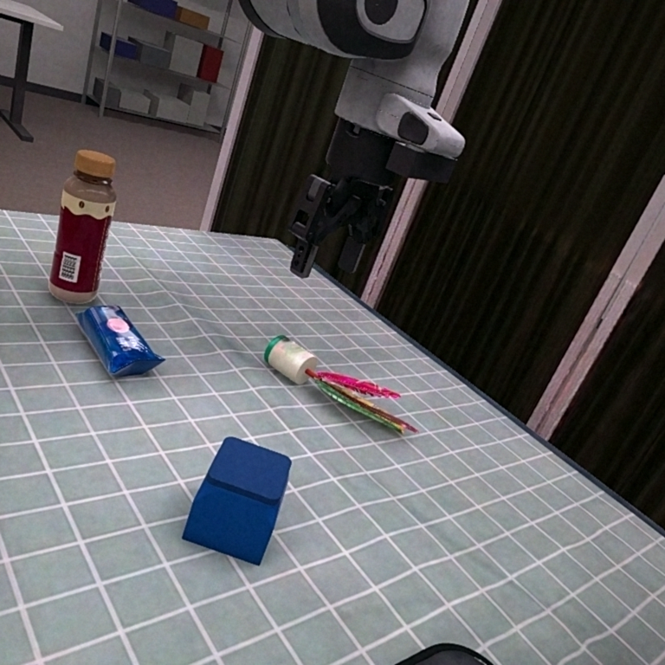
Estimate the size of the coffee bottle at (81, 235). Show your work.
Actual size ≈ 14.9 cm
Opposite edges: (68, 301), (93, 175)
Apparent size = sqrt((93 - 68)^2 + (301 - 175)^2) = 128 px
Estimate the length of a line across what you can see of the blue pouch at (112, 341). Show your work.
Actual size ≈ 4.8 cm
Opposite edges: (97, 352), (135, 327)
Apparent size = sqrt((135 - 97)^2 + (352 - 327)^2) = 45 px
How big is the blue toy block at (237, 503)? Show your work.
Actual size ≈ 8.3 cm
Opposite edges: (220, 552), (258, 445)
Apparent size = sqrt((258 - 220)^2 + (552 - 445)^2) = 114 px
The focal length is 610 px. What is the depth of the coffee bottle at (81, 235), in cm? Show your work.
Depth = focal length * actual size / apparent size = 610 * 14.9 / 128 = 71.0 cm
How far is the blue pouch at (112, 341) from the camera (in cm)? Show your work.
Depth = focal length * actual size / apparent size = 610 * 4.8 / 45 = 65.1 cm
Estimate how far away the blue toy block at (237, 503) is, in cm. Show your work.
Depth = focal length * actual size / apparent size = 610 * 8.3 / 114 = 44.4 cm
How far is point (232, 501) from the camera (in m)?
0.44
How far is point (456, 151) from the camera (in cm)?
59.2
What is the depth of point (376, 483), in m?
0.60
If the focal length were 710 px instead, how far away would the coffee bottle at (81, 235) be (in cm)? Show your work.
Depth = focal length * actual size / apparent size = 710 * 14.9 / 128 = 82.6 cm
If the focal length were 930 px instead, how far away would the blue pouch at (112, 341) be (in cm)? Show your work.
Depth = focal length * actual size / apparent size = 930 * 4.8 / 45 = 99.2 cm
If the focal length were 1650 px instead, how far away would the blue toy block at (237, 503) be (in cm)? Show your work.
Depth = focal length * actual size / apparent size = 1650 * 8.3 / 114 = 120.1 cm
